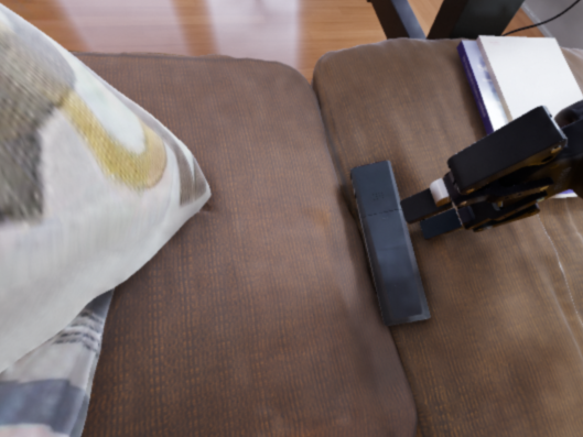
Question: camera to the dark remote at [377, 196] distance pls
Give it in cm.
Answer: 27.1 centimeters

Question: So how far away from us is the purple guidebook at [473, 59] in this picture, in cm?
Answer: 33.8 centimeters

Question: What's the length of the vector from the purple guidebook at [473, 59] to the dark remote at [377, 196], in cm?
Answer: 24.2 centimeters

